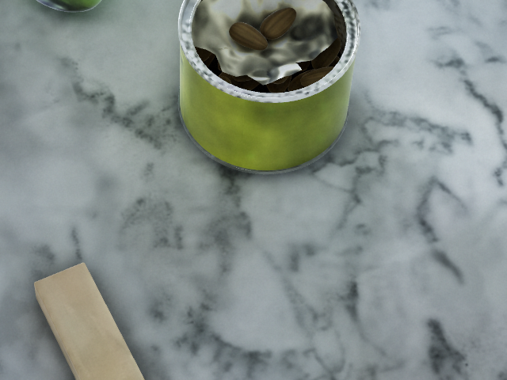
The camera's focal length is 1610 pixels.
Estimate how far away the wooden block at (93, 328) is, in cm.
71.3
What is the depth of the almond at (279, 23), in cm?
80.5
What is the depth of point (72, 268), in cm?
71.9
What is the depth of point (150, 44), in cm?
80.7
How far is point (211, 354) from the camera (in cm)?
71.6
